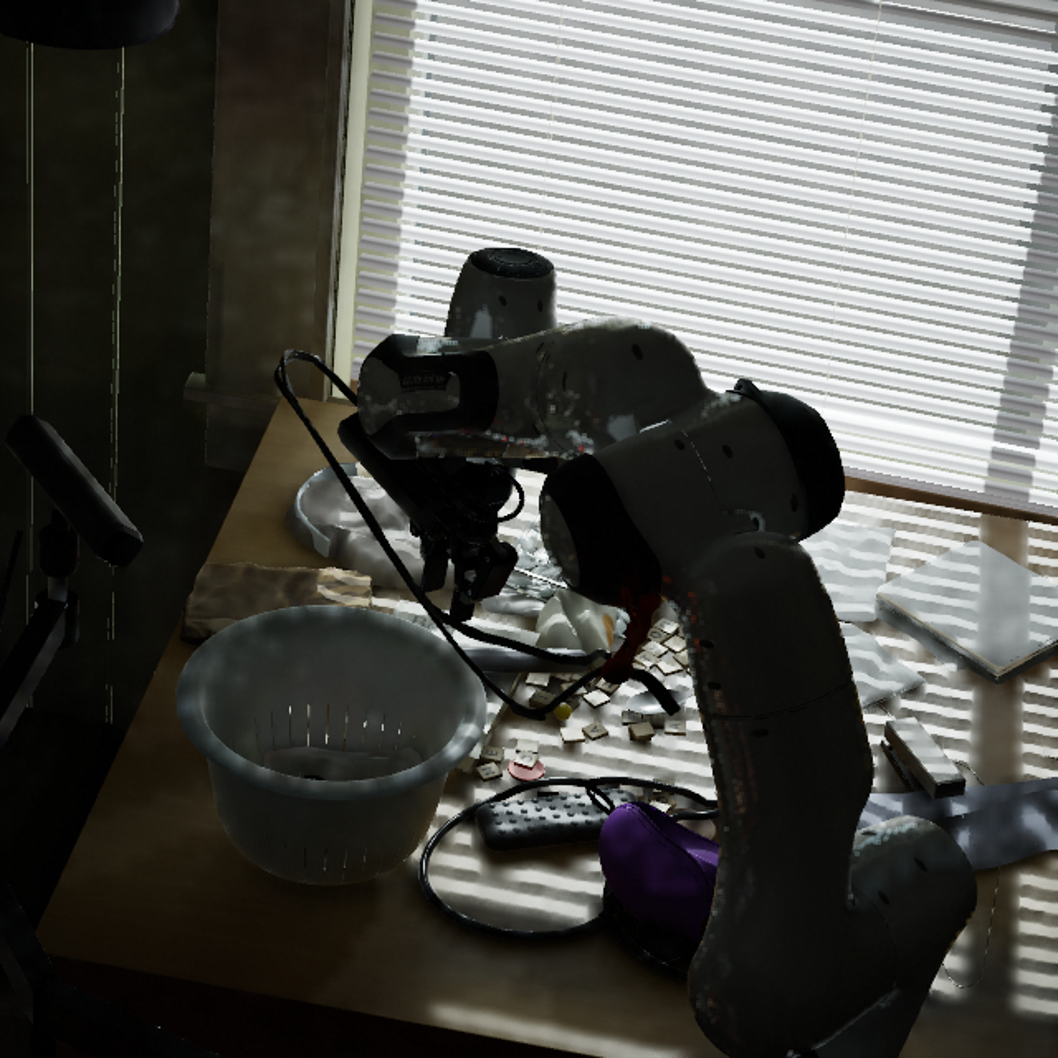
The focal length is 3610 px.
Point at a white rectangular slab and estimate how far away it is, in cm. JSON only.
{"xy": [951, 617], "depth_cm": 350.8}
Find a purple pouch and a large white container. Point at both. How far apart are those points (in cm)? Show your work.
Purple pouch: pixel (678, 862), depth ~ 311.7 cm
Large white container: pixel (341, 675), depth ~ 321.5 cm
Difference across the image ~ 33.5 cm
Depth difference = 321.5 - 311.7 = 9.8 cm
Straight-line distance = sqrt(difference across the image**2 + depth difference**2) = sqrt(33.5**2 + 9.8**2) = 34.9 cm
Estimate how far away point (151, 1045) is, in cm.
231.4
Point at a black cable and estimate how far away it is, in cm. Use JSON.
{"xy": [607, 915], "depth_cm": 311.9}
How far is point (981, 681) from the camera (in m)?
3.459
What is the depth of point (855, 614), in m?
3.526
